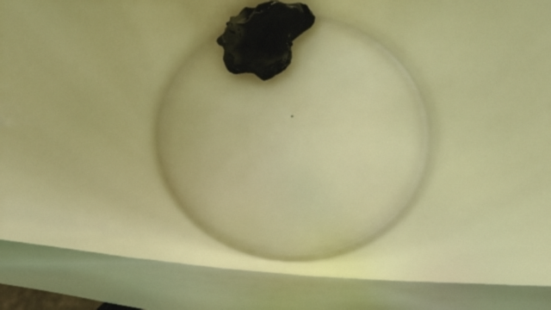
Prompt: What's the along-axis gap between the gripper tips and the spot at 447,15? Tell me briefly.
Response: About 13.9 cm, forward only.

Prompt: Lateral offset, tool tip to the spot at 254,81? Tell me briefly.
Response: Estimate: 2.7 cm left.

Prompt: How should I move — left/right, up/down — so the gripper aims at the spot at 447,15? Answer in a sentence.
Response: That's 10.0 cm right and 7.1 cm up.

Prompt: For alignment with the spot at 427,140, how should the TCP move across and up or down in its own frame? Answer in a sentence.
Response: Move the gripper 10.0 cm right and 1.2 cm down.

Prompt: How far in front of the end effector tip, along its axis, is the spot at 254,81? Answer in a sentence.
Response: That'd be 17.1 cm.

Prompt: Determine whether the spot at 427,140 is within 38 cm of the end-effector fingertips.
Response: Yes

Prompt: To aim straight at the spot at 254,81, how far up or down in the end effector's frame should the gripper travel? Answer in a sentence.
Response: Nudge it 2.4 cm up.

